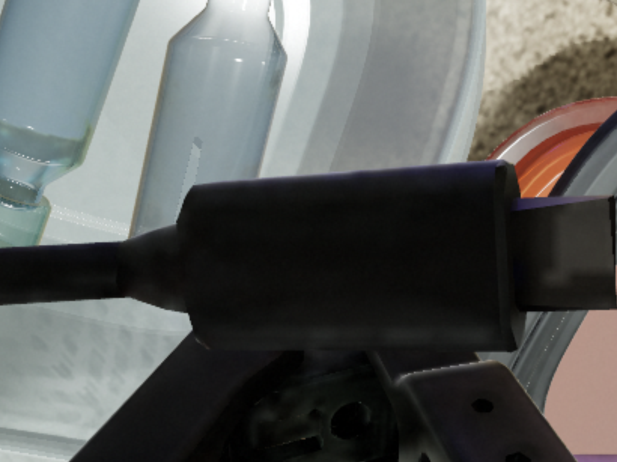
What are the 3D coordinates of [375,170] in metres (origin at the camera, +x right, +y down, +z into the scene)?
(0.005, -0.005, 0.071)

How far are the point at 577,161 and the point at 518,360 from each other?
6.0cm

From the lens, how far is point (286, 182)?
0.07 metres

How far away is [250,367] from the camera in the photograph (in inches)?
4.36

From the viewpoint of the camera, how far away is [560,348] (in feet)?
0.91

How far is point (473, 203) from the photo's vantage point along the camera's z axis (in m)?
0.07

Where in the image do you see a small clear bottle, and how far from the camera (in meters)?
(68,69), 0.251 meters

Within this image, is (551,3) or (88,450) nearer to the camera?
(88,450)

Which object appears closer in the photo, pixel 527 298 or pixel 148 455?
pixel 527 298

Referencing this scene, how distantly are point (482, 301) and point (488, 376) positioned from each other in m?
0.04

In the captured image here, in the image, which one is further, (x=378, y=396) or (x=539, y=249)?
(x=378, y=396)

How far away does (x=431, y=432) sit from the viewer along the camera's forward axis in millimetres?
94

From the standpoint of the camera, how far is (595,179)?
256 mm

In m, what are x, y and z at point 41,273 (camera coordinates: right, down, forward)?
(-0.022, 0.003, 0.078)

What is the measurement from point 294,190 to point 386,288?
0.034ft

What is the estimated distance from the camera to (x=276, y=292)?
0.07m

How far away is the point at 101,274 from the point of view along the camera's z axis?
0.08 m

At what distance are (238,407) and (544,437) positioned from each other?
3.6 centimetres
